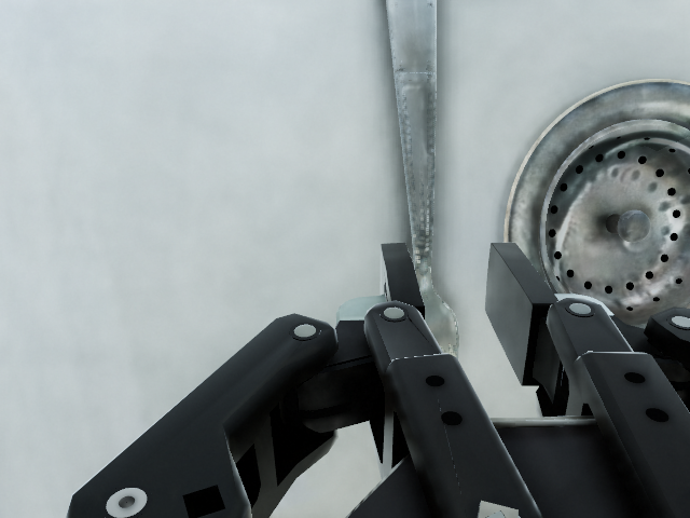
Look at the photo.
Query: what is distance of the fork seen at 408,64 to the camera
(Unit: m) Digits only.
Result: 0.213
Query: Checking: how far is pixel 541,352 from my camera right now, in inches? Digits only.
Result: 5.3
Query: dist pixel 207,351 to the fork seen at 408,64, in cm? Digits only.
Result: 12.3
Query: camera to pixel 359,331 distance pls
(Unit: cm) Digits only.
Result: 12.9
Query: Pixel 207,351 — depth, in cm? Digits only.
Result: 21.8
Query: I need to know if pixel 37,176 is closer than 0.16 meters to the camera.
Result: No.
